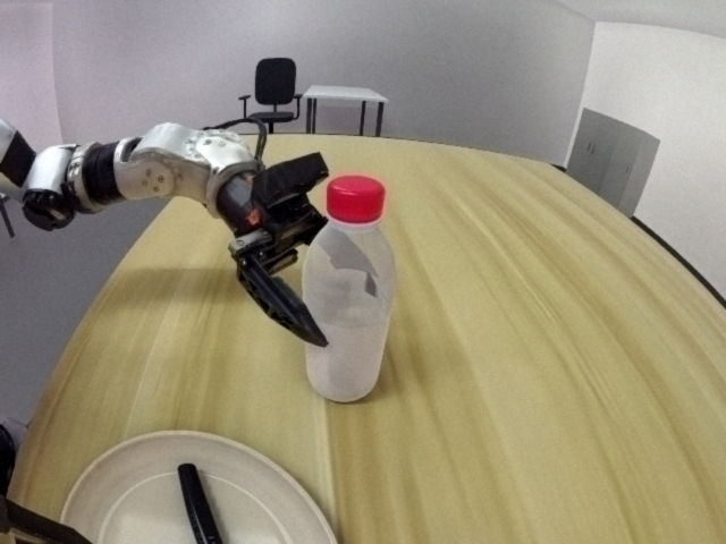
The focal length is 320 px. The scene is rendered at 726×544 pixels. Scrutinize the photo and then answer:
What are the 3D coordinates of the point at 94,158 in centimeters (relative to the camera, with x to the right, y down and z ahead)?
(-23.7, -10.1, 19.7)

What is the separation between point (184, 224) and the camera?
0.441 meters

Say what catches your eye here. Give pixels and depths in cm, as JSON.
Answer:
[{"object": "bottle", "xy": [345, 286], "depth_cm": 17.0}, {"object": "black marker pen", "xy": [197, 513], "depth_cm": 13.4}]

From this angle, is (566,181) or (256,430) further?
(566,181)

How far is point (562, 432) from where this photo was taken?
0.719 feet

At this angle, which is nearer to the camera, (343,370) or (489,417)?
(343,370)

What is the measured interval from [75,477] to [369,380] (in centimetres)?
25.9

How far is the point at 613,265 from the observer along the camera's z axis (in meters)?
0.473

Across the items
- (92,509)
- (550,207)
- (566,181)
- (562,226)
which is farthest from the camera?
(566,181)

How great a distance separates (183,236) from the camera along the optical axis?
41.5 centimetres

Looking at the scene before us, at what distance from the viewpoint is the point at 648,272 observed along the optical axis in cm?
47.4

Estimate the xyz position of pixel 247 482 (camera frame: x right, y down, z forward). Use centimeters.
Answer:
(-7.7, 14.1, 17.1)

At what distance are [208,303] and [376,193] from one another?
24.5 cm

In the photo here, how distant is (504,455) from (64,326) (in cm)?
186.8

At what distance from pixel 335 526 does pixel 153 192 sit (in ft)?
0.950

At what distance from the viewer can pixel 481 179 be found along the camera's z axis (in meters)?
0.748

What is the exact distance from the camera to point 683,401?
22.7 centimetres

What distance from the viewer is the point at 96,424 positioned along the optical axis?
178 millimetres
